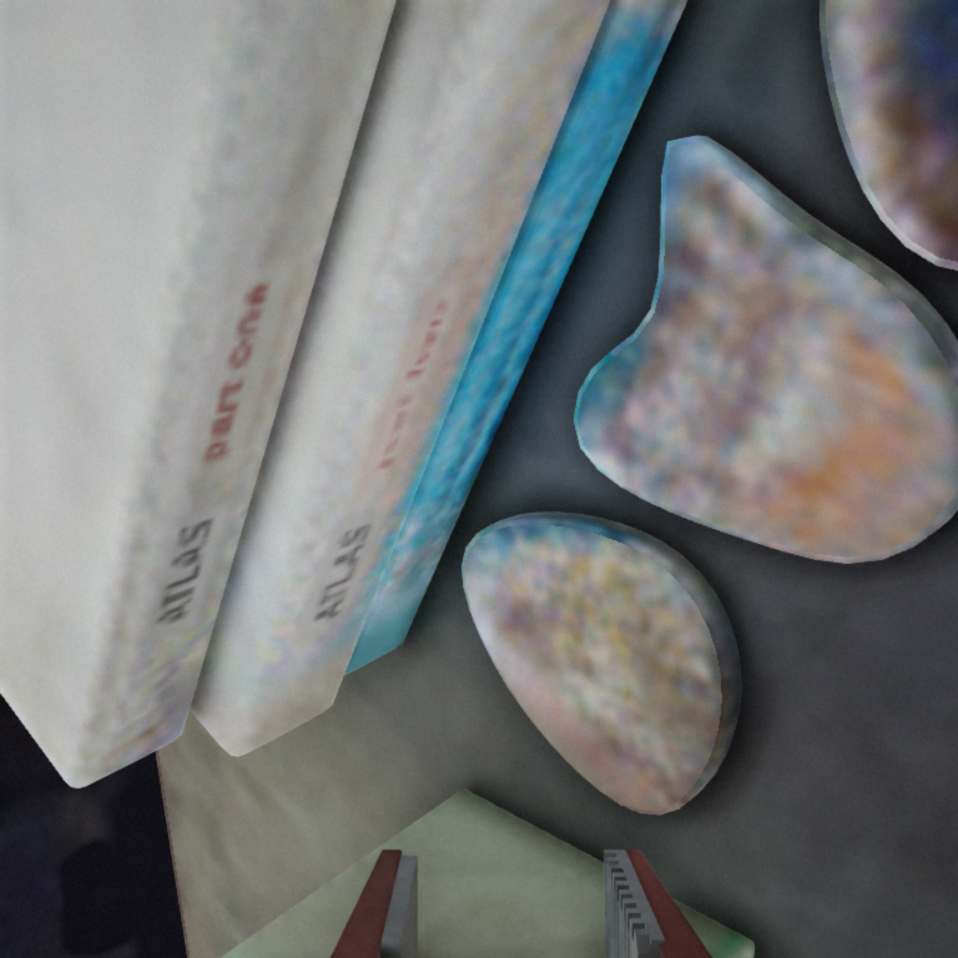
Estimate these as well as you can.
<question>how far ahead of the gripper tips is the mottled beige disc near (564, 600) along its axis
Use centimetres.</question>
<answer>1.1 cm</answer>
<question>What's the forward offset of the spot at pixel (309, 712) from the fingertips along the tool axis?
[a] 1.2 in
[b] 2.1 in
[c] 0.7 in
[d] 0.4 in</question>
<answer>a</answer>
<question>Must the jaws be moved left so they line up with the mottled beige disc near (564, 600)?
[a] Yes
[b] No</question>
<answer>b</answer>
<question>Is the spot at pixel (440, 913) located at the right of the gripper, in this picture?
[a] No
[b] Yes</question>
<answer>a</answer>
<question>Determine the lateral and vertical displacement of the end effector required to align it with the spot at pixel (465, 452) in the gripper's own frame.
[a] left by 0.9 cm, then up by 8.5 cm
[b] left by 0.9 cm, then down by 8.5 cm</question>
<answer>a</answer>
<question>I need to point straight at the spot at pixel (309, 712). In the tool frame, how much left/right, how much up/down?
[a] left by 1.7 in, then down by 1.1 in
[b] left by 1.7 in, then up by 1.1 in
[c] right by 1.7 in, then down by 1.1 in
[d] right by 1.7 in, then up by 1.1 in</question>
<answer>b</answer>
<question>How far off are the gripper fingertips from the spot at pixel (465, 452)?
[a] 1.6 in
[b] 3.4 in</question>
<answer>b</answer>
